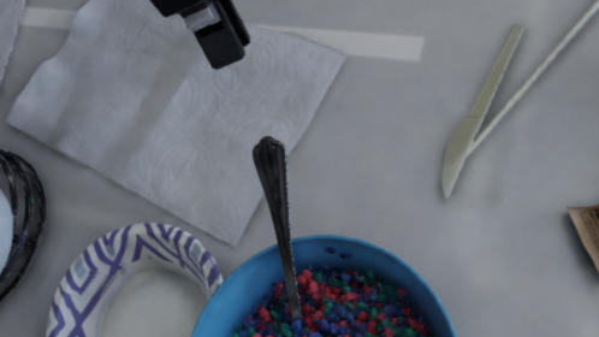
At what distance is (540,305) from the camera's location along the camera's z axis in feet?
1.444

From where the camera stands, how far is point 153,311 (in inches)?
20.91

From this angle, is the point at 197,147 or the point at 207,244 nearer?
the point at 207,244

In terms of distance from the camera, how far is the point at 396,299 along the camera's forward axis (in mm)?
433

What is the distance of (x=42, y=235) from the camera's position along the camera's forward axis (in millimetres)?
598

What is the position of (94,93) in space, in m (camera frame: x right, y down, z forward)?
(-0.189, -0.069, 0.635)

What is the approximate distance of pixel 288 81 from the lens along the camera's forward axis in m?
0.568

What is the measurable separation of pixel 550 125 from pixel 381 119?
0.122m

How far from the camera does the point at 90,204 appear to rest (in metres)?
0.593

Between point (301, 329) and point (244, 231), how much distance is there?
11.2cm

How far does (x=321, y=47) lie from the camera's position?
569mm

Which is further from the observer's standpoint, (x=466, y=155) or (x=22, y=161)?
(x=22, y=161)

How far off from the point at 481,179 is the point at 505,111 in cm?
5.3

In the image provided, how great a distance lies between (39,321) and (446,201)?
34.5cm

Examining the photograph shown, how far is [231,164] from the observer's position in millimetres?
552

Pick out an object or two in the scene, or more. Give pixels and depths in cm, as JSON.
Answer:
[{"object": "blue bowl", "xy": [235, 295], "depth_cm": 45.6}, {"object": "spoon", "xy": [265, 163], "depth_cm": 44.1}]

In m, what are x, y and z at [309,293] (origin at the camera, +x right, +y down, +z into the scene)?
(0.007, 0.082, 0.449)

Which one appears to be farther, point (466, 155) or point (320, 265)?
point (466, 155)
